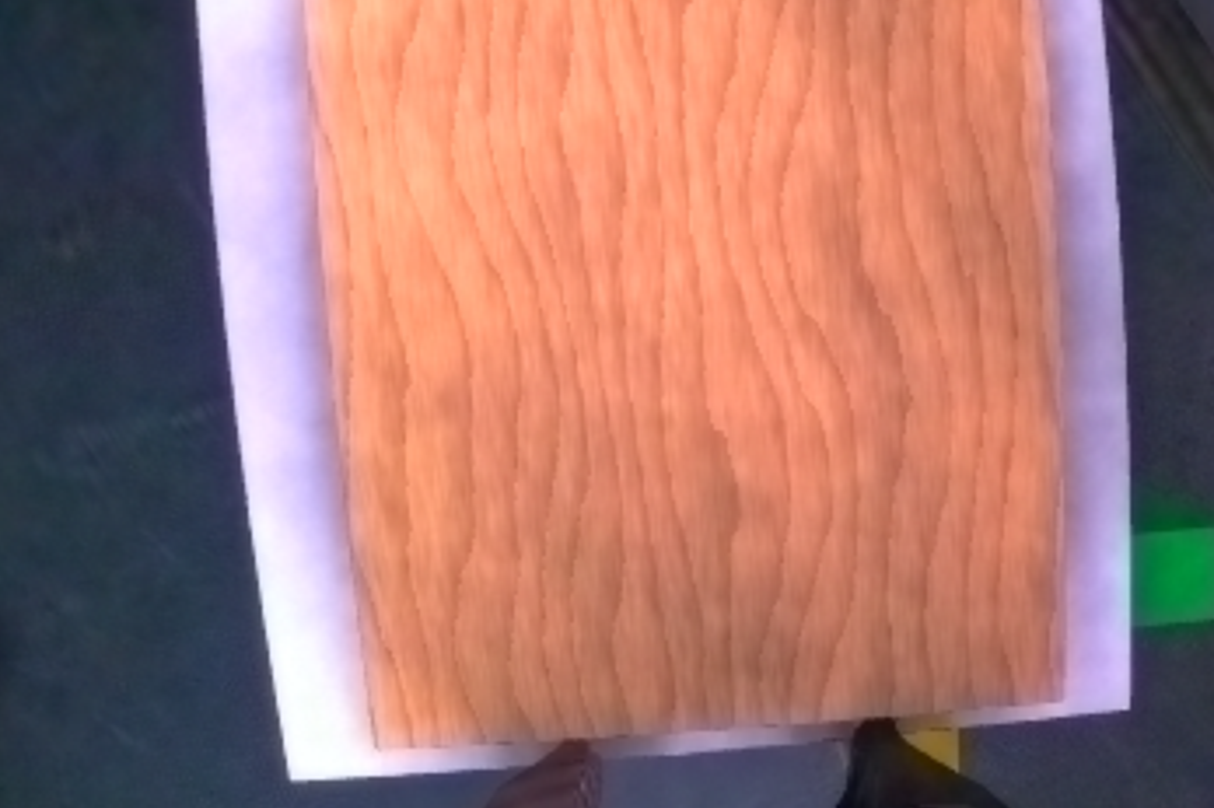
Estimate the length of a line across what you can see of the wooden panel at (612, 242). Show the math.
Real span ≈ 9.0 cm
Edge pixels: (321, 263), (1056, 211)
Span in pixels = √((1056 - 321)² + (263 - 211)²) = 737 px
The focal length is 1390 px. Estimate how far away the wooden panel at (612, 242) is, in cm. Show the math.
Distance from the camera = focal length · real span / span in pixels = 1390 · 9.0 / 737 = 17.0 cm
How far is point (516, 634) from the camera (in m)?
0.173
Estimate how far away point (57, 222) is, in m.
0.334
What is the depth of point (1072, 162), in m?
0.168
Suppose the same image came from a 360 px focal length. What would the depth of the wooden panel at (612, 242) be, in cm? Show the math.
Distance from the camera = focal length · real span / span in pixels = 360 · 9.0 / 737 = 4.4 cm
